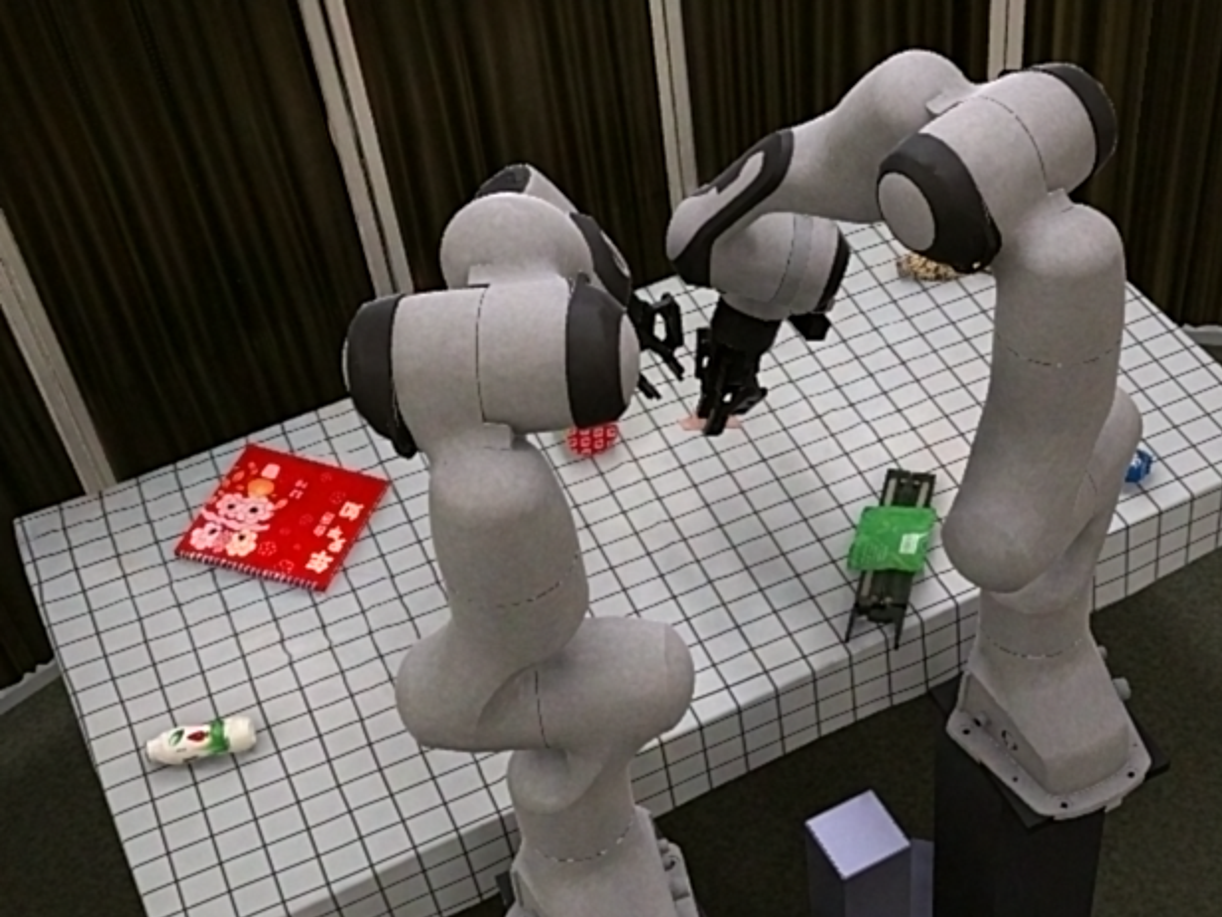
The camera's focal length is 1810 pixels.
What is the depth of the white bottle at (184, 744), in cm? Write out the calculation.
True size ≈ 11.5 cm
Edges: (144, 753), (253, 729)
Size in pixels = sqrt((253 - 144)^2 + (753 - 729)^2) = 112 px
Distance = focal length * true size / size in pixels = 1810 * 11.5 / 112 = 185.8 cm
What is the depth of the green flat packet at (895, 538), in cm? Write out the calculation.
True size ≈ 8.3 cm
Edges: (855, 538), (927, 538)
Size in pixels = 927 - 855 = 72 px
Distance = focal length * true size / size in pixels = 1810 * 8.3 / 72 = 208.7 cm
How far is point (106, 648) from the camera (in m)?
2.076
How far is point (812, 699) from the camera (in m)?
2.023
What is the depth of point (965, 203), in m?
1.428
